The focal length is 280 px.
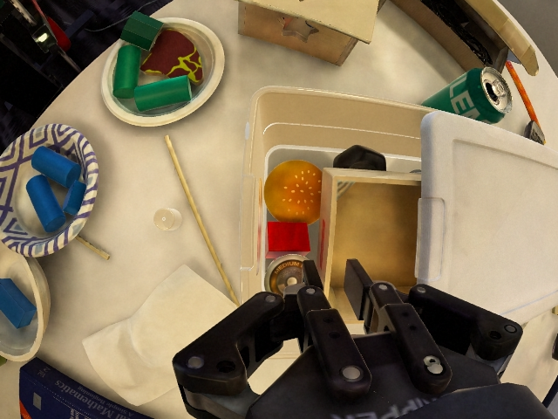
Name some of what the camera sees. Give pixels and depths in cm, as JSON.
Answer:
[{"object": "blue cylinder", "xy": [48, 156], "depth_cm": 23.6}, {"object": "toy steak", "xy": [169, 44], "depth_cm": 28.0}, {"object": "green eight-sided block", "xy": [142, 33], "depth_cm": 25.0}, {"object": "wooden stick", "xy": [173, 154], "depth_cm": 28.5}, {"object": "cardboard box", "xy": [487, 10], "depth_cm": 24.3}]

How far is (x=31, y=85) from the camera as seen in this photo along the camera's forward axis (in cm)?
30.3

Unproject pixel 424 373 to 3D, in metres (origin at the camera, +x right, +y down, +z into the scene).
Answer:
(0.041, 0.046, 0.064)

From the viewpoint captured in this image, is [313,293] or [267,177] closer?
[313,293]

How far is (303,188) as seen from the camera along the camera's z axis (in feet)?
0.930

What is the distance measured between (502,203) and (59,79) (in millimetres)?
1565

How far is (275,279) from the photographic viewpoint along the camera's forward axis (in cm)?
25.1

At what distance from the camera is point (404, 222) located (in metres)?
0.272

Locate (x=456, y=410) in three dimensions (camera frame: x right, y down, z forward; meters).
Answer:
(0.029, 0.033, 0.032)

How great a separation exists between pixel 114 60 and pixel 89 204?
0.178 meters

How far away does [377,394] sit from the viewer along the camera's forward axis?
0.211 ft

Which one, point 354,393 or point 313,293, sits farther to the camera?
point 313,293

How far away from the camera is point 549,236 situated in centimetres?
22.7

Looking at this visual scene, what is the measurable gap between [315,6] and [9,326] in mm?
493

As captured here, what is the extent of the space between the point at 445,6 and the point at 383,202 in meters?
0.361

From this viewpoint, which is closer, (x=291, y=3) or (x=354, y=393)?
(x=354, y=393)

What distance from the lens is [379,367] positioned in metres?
0.076

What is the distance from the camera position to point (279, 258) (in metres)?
0.252
